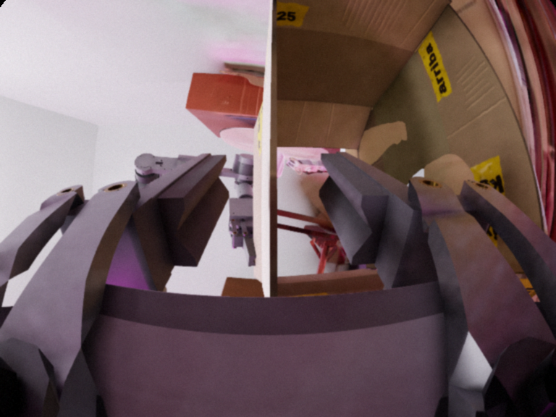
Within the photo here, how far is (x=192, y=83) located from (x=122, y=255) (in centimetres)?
104.8

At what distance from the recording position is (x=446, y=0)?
14.6cm

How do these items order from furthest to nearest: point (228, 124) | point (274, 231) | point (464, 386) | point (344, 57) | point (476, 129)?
point (228, 124)
point (344, 57)
point (476, 129)
point (274, 231)
point (464, 386)

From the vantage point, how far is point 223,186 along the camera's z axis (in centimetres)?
10.9

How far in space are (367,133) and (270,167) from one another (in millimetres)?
413

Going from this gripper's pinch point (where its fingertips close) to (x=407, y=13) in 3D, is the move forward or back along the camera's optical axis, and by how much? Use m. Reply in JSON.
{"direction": "forward", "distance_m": 0.073}

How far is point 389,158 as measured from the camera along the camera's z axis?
0.355m

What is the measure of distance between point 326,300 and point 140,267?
4.5 cm

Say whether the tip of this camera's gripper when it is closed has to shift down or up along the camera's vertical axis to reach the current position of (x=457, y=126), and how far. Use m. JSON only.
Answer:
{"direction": "up", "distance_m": 0.075}

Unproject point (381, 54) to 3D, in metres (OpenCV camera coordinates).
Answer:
(0.147, -0.218, 0.263)

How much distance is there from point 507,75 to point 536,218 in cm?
14.2

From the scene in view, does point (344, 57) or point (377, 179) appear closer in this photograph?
point (377, 179)

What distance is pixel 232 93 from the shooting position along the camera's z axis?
2.935ft

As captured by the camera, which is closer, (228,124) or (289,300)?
(289,300)

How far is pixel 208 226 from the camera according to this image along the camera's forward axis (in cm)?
7.8

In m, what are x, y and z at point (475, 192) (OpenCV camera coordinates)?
(0.047, -0.004, 0.042)

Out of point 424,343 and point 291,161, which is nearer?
point 424,343

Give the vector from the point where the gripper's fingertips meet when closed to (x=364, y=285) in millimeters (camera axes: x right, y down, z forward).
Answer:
(98, 102, 131)

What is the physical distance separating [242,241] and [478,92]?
42.5 cm

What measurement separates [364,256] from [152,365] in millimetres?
59

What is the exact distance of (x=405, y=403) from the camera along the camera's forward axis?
1.2 centimetres

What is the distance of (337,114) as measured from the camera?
410 mm

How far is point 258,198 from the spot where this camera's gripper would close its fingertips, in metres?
0.263

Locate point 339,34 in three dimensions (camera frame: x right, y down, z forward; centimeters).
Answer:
(7.7, -22.0, 23.6)

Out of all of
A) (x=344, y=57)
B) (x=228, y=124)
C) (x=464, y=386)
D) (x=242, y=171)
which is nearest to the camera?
(x=464, y=386)

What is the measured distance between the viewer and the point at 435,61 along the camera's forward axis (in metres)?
0.210

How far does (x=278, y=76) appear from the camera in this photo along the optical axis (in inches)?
12.61
